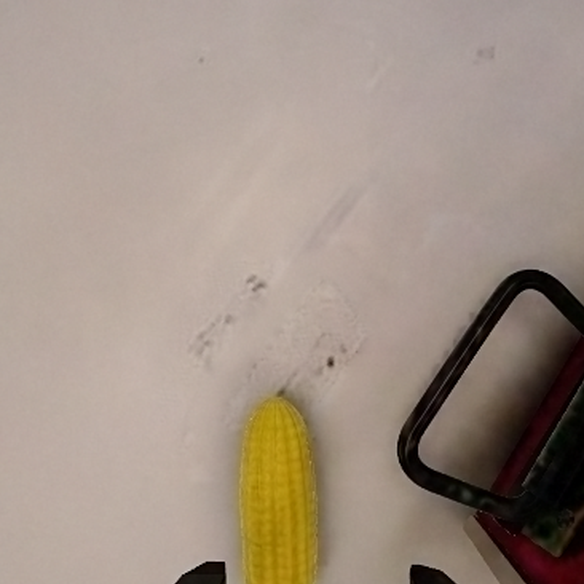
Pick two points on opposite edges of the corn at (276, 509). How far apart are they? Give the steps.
True size ≈ 3.3 cm
Edges: (241, 509), (317, 509)
Apparent size = 317 − 241 = 76 px
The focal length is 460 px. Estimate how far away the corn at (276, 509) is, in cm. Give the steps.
Distance = focal length × true size / apparent size = 460 × 3.3 / 76 = 20.0 cm
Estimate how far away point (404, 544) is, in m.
0.23
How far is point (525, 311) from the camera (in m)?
0.23
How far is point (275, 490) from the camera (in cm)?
19.4
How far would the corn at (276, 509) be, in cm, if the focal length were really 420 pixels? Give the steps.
Distance = focal length × true size / apparent size = 420 × 3.3 / 76 = 18.2 cm
